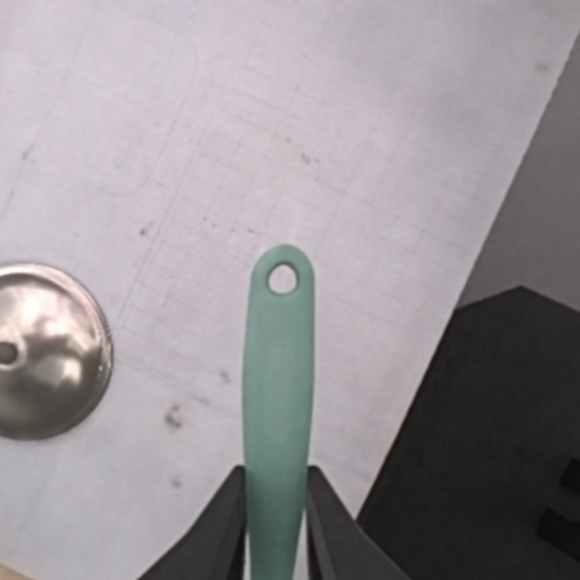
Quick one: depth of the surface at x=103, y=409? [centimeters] around 31.4 cm
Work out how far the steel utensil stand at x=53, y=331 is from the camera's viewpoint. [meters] around 0.315 m
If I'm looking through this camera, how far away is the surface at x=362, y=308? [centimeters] around 33.3 cm
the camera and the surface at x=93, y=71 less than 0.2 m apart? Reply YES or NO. NO
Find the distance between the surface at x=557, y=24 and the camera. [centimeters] around 38.1 cm
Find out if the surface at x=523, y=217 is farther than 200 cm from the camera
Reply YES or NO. NO
